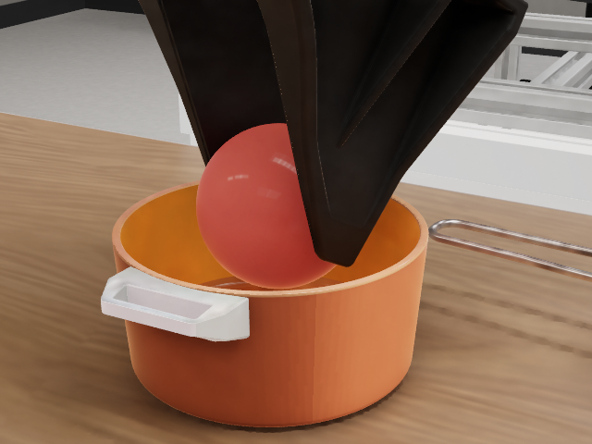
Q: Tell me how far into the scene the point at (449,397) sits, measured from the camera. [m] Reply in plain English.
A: As far as I can tell, the point at (449,397) is 0.26 meters from the camera.
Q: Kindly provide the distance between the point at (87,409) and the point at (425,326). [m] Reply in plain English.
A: In the real scene, the point at (87,409) and the point at (425,326) are separated by 0.10 meters, point to point.
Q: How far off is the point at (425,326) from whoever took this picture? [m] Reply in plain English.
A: The camera's distance to the point at (425,326) comes out to 0.30 meters.
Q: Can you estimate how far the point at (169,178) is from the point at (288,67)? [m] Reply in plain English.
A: A straight line from the point at (288,67) to the point at (169,178) would be 0.21 meters long.
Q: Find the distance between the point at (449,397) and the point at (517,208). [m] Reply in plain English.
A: In the real scene, the point at (449,397) and the point at (517,208) are separated by 0.14 meters, point to point.
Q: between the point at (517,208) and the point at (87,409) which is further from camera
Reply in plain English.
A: Between the point at (517,208) and the point at (87,409), the greater distance from the camera belongs to the point at (517,208).
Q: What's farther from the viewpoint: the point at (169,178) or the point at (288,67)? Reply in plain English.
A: For the point at (169,178) versus the point at (288,67), the deeper object is the point at (169,178).
